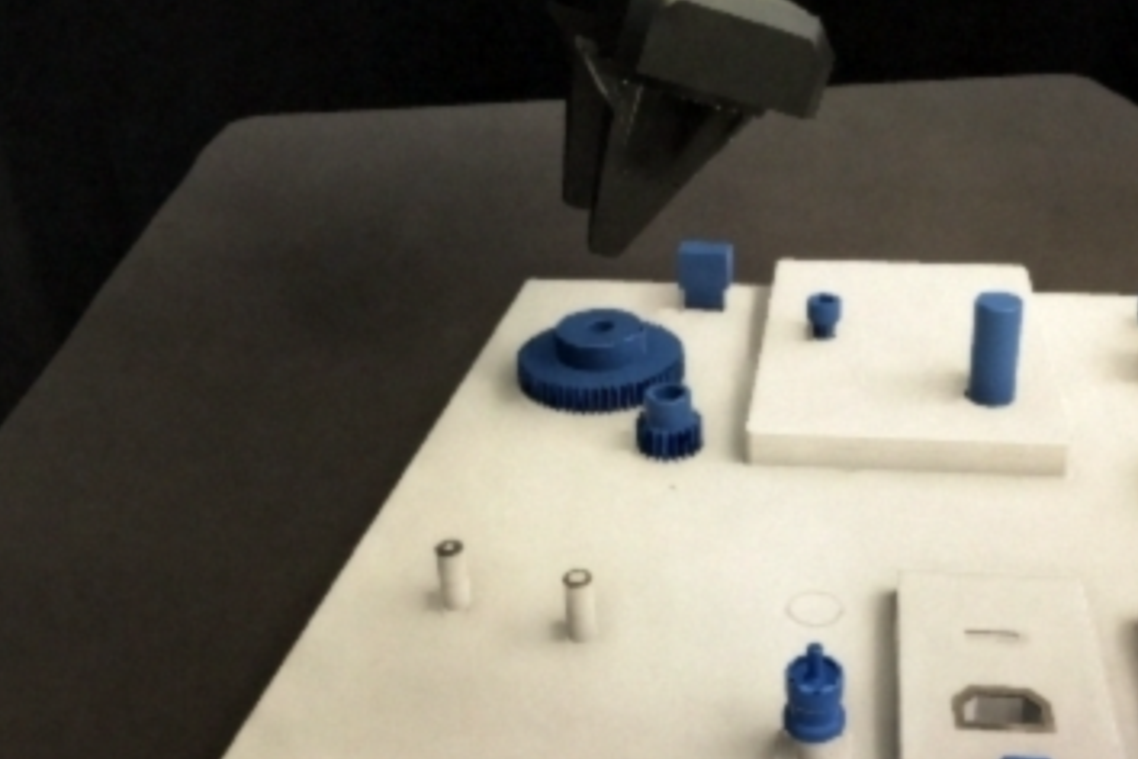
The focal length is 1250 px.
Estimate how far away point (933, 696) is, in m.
0.303
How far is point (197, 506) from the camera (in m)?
0.408
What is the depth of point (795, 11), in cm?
34.7
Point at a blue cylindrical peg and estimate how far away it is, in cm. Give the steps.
Location: (988, 320)
Edges: (989, 407), (1000, 293)
Apparent span = √((1000 − 989)² + (407 − 293)²) = 115 px
Real span ≈ 3.9 cm
Distance = focal length × real span / apparent span = 1250 × 3.9 / 115 = 42.4 cm
